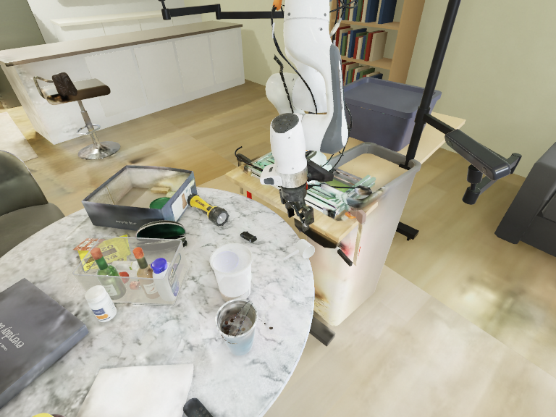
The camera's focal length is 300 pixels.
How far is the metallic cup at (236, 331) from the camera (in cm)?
73.9
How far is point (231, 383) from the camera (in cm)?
70.5
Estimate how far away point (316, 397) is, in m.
1.34
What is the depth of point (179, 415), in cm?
65.2
